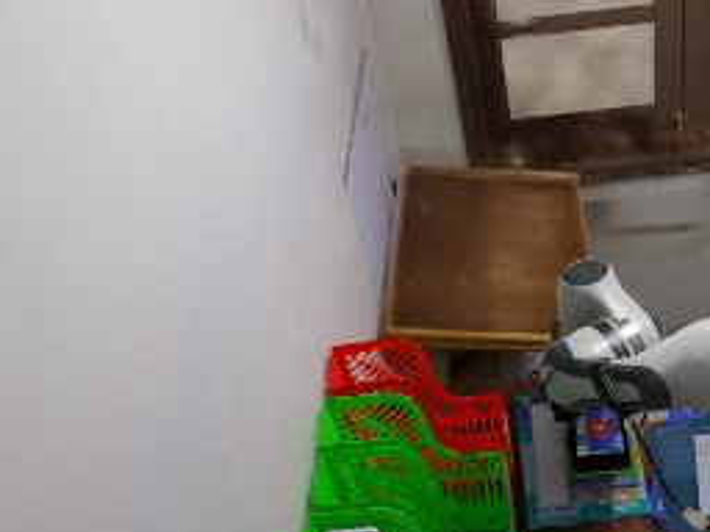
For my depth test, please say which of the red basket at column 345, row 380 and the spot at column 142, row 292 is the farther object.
Looks like the red basket at column 345, row 380.
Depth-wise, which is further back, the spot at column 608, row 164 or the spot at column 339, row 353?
Farther: the spot at column 608, row 164
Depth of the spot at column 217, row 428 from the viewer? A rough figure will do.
I'd estimate 39 inches.
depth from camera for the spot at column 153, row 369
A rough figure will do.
It's roughly 34 inches from the lens.
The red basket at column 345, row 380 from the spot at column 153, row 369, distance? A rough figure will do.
Around 26 inches, point to point.
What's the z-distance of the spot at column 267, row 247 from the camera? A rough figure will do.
I'd estimate 48 inches.
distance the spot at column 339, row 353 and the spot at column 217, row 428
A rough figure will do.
Around 19 inches.
